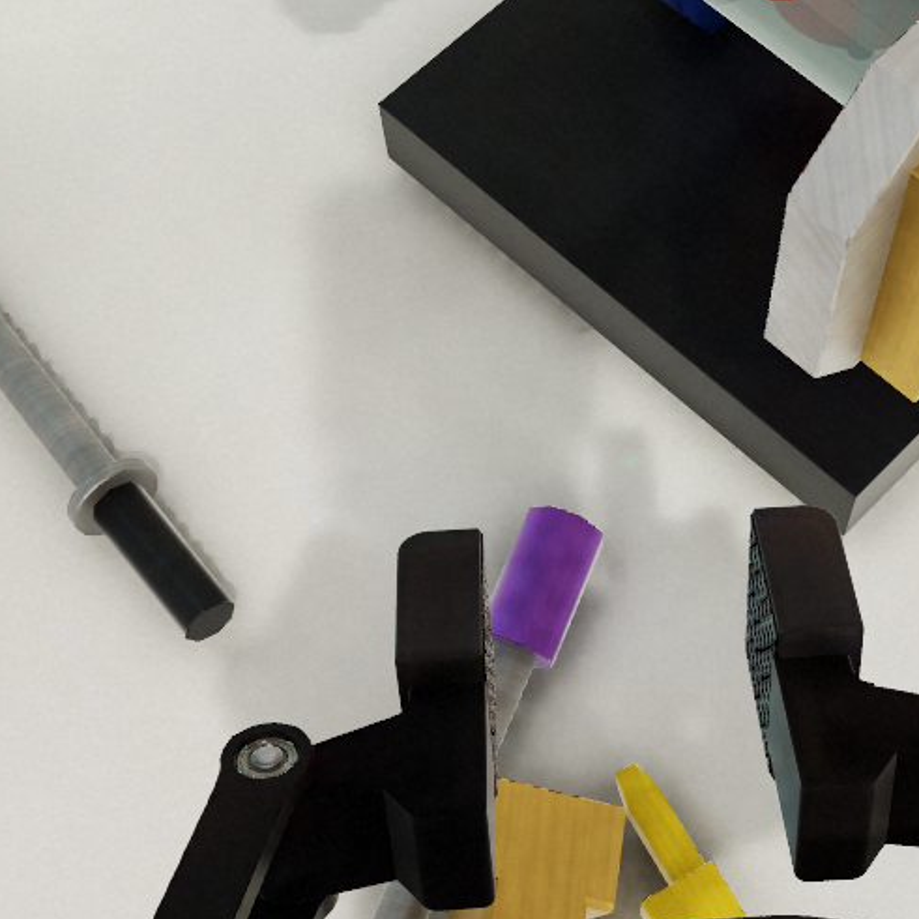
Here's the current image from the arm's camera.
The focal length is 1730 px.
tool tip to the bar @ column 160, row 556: 13.6 cm
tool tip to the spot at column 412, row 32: 20.6 cm
